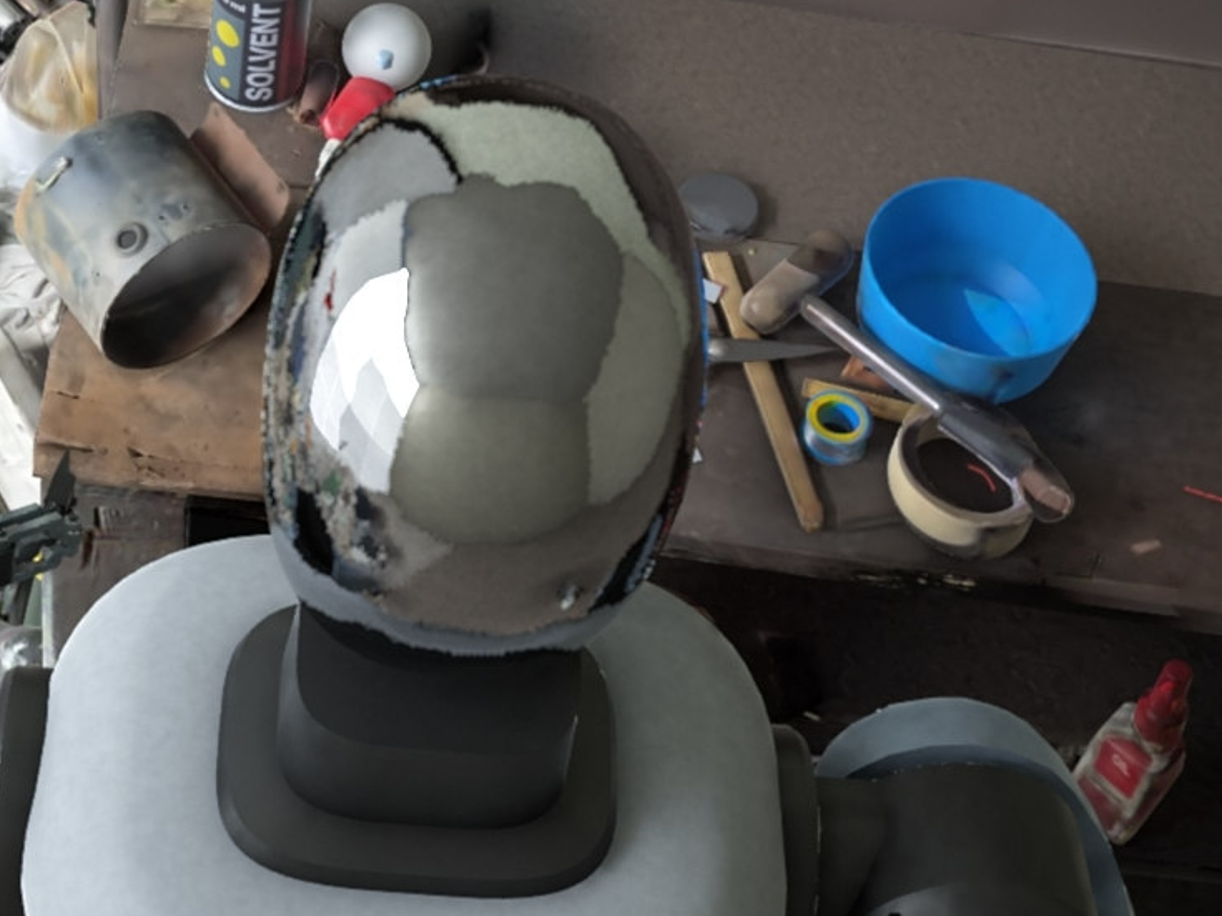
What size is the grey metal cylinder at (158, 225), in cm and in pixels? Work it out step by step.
Physical span ≈ 15.0 cm
Opposite edges: (61, 297), (259, 151)
Span in the image = √((259 - 61)² + (297 - 151)²) = 246 px
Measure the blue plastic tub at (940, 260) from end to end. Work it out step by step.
Physical span ≈ 15.0 cm
Opposite edges: (874, 216), (1067, 349)
Span in the image = √((1067 - 874)² + (349 - 216)²) = 234 px
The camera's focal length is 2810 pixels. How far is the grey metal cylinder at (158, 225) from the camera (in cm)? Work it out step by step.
Distance = focal length × physical span / span in the image = 2810 × 15.0 / 246 = 171.3 cm
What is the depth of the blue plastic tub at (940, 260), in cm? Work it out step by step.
Distance = focal length × physical span / span in the image = 2810 × 15.0 / 234 = 180.1 cm
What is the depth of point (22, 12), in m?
2.543
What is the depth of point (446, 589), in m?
0.800
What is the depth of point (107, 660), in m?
0.995
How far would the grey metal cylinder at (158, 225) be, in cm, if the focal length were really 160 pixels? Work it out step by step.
Distance = focal length × physical span / span in the image = 160 × 15.0 / 246 = 9.8 cm
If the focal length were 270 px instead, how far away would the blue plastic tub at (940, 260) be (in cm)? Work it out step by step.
Distance = focal length × physical span / span in the image = 270 × 15.0 / 234 = 17.3 cm
